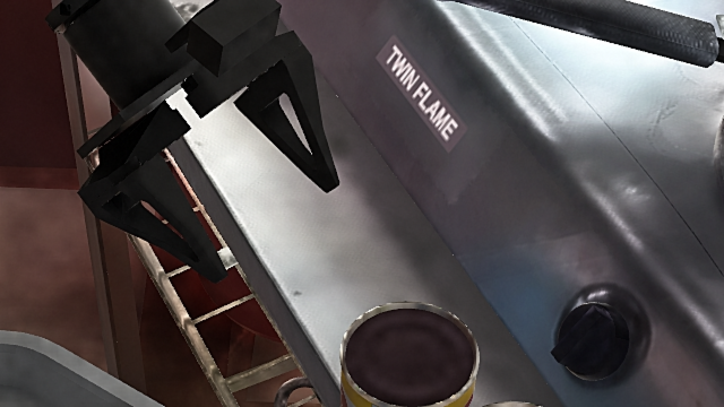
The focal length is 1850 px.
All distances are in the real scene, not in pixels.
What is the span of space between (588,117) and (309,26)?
23.0 centimetres

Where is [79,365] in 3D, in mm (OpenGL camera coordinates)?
(-133, -77, -871)

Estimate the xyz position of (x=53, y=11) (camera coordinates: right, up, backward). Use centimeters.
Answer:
(-16.2, 10.1, -97.0)

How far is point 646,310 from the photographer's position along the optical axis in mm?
1007

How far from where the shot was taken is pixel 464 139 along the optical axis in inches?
44.14

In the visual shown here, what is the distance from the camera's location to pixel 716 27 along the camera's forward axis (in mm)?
1158

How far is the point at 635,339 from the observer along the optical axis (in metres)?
1.01

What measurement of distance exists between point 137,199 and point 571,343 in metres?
0.25

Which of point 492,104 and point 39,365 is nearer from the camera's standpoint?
point 39,365

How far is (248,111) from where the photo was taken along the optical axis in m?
1.05

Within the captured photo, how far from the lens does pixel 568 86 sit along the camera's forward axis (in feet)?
3.66

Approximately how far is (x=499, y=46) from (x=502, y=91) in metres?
0.04

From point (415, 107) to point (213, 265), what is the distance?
237 millimetres

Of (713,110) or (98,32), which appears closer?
(98,32)

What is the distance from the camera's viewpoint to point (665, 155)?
1.08 meters

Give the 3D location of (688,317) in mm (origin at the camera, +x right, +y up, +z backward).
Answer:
(175, -61, -991)

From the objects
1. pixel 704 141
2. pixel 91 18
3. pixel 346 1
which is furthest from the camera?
pixel 346 1

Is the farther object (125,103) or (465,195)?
(465,195)

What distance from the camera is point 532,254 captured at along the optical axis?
1068 mm

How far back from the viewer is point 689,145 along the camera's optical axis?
3.553 feet

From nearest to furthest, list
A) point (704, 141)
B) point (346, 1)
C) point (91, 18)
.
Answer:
point (91, 18)
point (704, 141)
point (346, 1)

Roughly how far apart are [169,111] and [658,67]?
12.38 inches

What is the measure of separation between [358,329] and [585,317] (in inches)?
4.89
